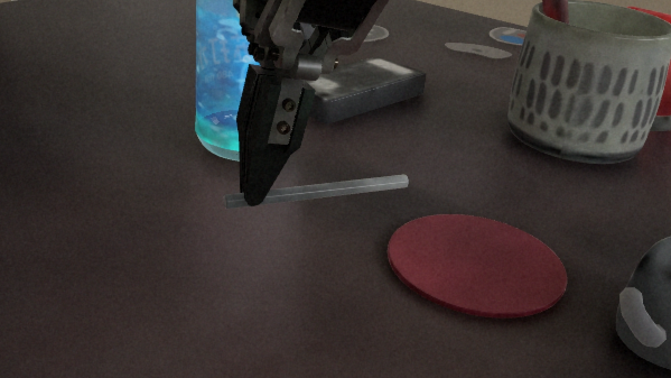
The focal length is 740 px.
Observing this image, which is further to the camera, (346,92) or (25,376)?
(346,92)

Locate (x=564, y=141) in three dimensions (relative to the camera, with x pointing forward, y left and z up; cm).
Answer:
(49.8, -15.4, 3.2)

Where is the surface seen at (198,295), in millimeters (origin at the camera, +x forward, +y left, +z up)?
(334, 62, -48)

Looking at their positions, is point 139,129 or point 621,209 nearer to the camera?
point 621,209

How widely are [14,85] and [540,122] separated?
37.5 centimetres

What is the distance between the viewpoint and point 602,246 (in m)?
0.408

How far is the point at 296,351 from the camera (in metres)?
0.307

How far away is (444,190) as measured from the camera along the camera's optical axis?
0.451m

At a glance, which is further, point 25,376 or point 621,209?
point 621,209

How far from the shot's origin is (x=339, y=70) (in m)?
0.579

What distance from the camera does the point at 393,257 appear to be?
0.371 meters

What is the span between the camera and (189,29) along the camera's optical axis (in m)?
0.700

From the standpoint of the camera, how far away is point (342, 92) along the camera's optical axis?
1.745 feet

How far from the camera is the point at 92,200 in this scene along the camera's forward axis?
1.314ft

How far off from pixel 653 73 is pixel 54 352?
0.393m

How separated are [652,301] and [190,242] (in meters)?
0.217

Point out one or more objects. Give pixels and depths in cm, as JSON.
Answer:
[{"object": "sticker", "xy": [511, 38], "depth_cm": 77.3}, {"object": "grey green patterned mug", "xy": [575, 90], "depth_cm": 48.1}, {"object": "red round coaster", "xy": [471, 282], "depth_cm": 35.7}, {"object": "thin grey rod", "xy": [272, 194], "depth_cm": 33.1}]

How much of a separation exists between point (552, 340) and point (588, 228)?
116 mm
